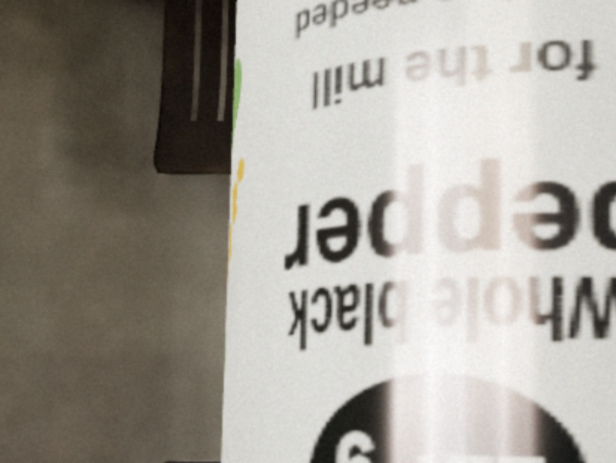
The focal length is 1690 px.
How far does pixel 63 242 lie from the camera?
0.592 metres

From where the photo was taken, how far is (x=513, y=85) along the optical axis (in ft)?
0.417

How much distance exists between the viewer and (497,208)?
126mm

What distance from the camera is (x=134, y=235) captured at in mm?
598

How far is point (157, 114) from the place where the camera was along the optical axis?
612 millimetres

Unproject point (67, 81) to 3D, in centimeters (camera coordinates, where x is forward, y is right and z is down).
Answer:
(60.7, -8.7, -5.4)

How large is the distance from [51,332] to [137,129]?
81 mm

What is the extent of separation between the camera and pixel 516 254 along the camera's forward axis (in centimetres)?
12.5

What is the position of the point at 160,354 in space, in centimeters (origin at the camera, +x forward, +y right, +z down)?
(58.9, -5.2, 4.3)

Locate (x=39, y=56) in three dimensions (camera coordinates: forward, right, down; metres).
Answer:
(0.607, -0.097, -0.063)

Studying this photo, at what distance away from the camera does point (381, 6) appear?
0.134 meters

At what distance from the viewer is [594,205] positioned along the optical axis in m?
0.124

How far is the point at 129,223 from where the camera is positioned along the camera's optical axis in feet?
1.965
